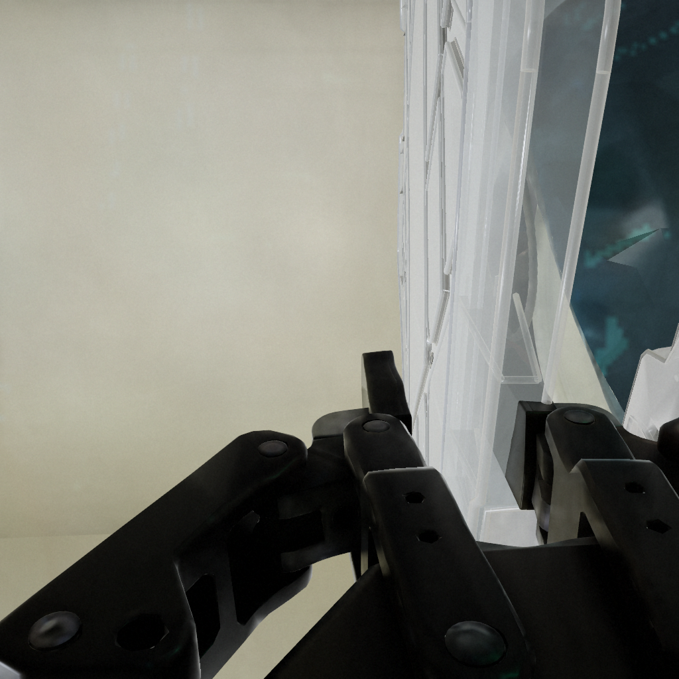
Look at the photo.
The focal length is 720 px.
Is it the case that the spot at pixel (262, 117) is closer to the camera than the spot at pixel (101, 637)?
nope

The spot at pixel (88, 615) and the spot at pixel (56, 87): distance? Give it in metres.
around 1.33 m

Could you estimate how far the spot at pixel (88, 615) is from the camera? Give it in metres.
around 0.08 m

For the spot at pixel (138, 427) and the spot at pixel (394, 187), whose distance to the camera is larger?
the spot at pixel (138, 427)

quick q: the spot at pixel (56, 87) under 0.98 m from the cam?
nope

How far away from the viewer does the spot at pixel (598, 562) sit? Give it in metres.
around 0.10 m

Estimate the distance that separates the spot at pixel (262, 117) and the spot at pixel (394, 187). Give it in metres.
around 0.30 m

